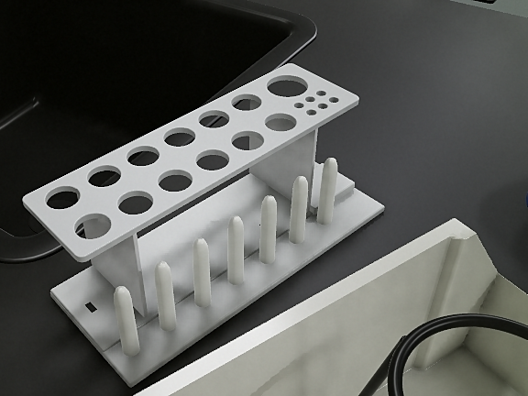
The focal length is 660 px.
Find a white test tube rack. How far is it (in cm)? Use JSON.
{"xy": [132, 287], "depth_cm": 43.4}
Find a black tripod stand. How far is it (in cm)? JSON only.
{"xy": [395, 388], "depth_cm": 25.8}
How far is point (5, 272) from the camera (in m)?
0.492
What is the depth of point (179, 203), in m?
0.402
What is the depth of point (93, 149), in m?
1.041
